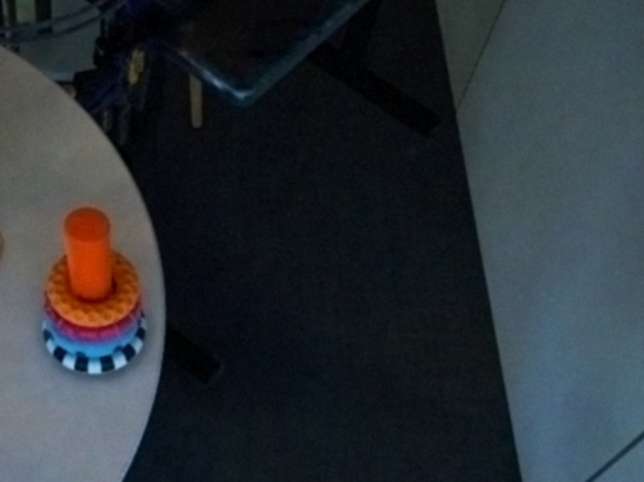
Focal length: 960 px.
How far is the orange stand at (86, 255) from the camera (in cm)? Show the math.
Actual size ≈ 3.9 cm
Edges: (67, 256), (111, 254)
Size in the image = sqrt((111 - 67)^2 + (256 - 254)^2) = 44 px
Depth = focal length * actual size / size in the image = 960 * 3.9 / 44 = 85.1 cm
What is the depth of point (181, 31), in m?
1.222
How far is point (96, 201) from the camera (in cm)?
110.2
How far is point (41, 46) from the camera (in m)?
2.006
